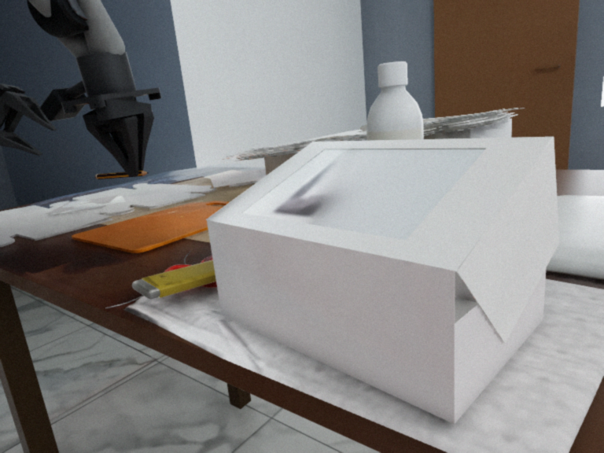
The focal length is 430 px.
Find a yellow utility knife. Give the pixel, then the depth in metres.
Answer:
(155,285), 0.317 metres

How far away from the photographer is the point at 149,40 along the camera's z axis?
2.196 meters

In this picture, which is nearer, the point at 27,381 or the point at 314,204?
the point at 314,204

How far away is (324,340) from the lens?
0.771 ft

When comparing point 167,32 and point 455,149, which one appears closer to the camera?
point 455,149

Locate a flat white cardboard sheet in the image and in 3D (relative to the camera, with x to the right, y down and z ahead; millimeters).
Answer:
(158, 194), at (-290, -64, 867)

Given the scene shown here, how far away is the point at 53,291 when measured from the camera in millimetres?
412

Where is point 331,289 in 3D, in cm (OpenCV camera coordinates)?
(1.5, 3.3, 22.1)

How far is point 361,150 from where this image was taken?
0.307m

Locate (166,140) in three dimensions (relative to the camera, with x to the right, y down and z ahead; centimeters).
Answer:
(-73.7, -46.8, 233.2)

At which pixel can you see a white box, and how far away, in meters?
(357, 281), 0.206 meters

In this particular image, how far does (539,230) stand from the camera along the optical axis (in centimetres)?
23.3

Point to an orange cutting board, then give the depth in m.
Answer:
(167, 232), 0.566 m

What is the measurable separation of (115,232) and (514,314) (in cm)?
52.3

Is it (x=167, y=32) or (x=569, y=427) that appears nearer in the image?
(x=569, y=427)

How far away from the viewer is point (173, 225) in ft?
1.973

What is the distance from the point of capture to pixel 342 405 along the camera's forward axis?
21.1 cm

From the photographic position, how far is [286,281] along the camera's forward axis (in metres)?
0.246

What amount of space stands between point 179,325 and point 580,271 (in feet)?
0.986

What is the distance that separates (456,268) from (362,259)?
46 mm

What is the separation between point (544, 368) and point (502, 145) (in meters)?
0.121
